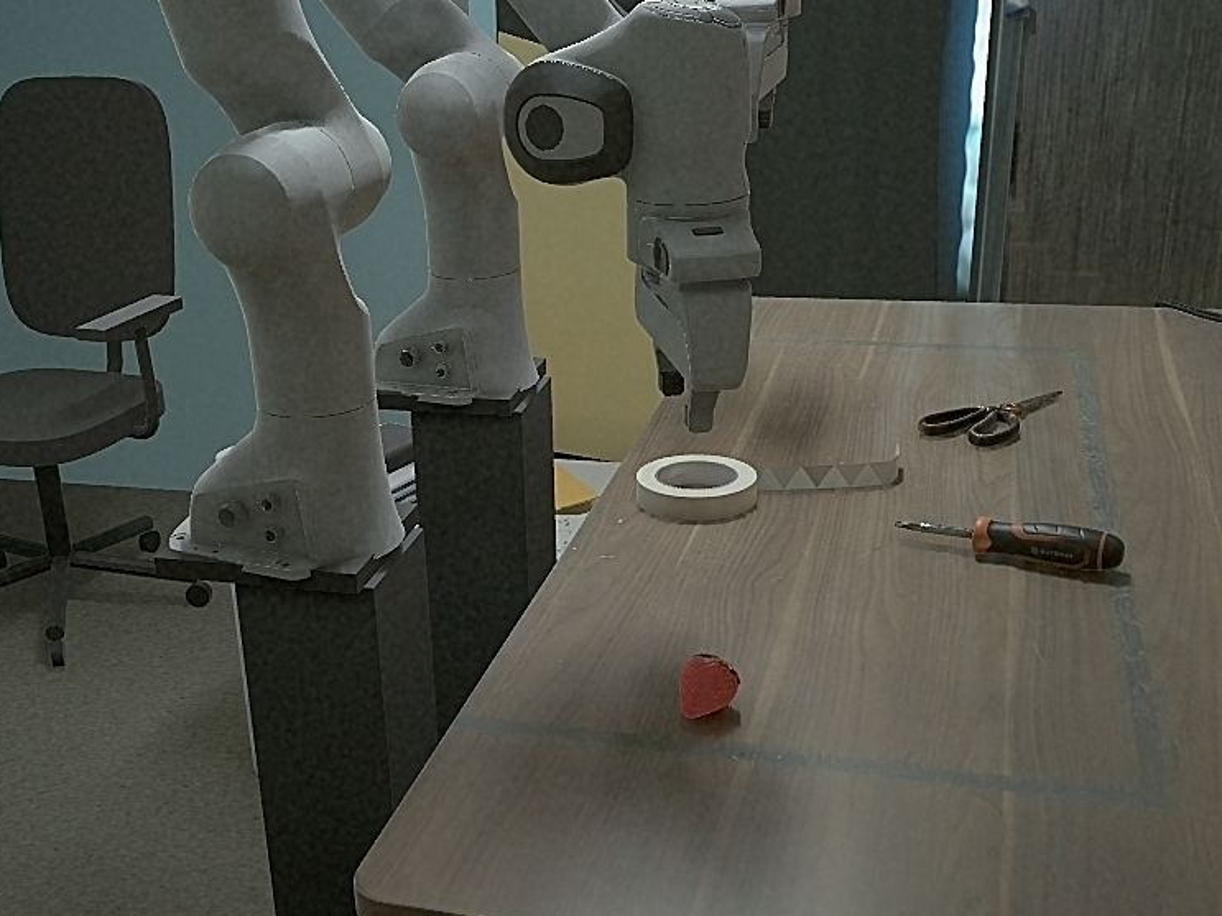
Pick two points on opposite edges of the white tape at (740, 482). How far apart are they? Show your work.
Physical size ≈ 26.5 cm
Edge pixels: (636, 490), (896, 477)
Size in pixels = √((896 − 636)² + (490 − 477)²) = 260 px
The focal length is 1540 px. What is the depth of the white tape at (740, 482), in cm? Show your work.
Distance = focal length × physical size ÷ size in pixels = 1540 × 26.5 ÷ 260 = 157.0 cm
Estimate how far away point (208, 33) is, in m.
1.248
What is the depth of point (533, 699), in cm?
118.0
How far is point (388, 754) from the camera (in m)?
1.464
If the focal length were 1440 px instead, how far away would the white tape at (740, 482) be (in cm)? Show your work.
Distance = focal length × physical size ÷ size in pixels = 1440 × 26.5 ÷ 260 = 146.8 cm
